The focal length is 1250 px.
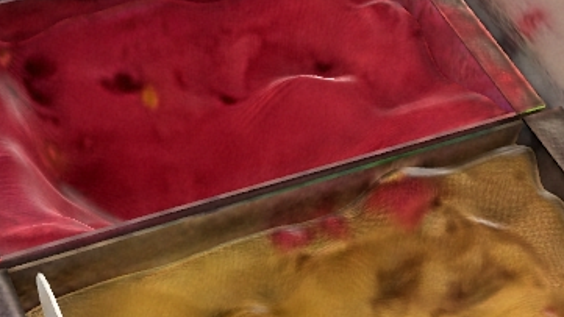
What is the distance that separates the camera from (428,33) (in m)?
0.51

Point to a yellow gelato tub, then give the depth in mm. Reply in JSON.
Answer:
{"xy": [328, 283], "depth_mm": 438}

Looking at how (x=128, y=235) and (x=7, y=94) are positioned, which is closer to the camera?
(x=128, y=235)

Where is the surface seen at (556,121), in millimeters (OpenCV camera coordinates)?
(100, -13, 472)

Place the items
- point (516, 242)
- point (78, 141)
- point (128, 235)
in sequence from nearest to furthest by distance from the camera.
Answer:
point (128, 235), point (516, 242), point (78, 141)

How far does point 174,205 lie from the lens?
1.732ft

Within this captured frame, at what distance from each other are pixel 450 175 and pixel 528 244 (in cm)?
3.7

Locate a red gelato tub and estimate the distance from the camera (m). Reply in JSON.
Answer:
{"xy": [296, 39], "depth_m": 0.534}

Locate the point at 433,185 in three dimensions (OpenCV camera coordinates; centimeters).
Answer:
(5.4, 1.0, 45.5)

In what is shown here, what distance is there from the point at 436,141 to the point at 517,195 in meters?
0.04

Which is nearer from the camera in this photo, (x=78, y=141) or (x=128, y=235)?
(x=128, y=235)

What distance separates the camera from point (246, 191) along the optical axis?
0.43 metres

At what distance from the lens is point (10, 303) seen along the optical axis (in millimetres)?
388

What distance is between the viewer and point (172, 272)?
42.4 centimetres

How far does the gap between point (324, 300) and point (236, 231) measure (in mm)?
39

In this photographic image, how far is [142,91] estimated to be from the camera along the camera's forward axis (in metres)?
0.52

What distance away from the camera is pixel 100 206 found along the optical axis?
0.51m

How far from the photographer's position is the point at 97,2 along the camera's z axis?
498 millimetres

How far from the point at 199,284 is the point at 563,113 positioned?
152 mm
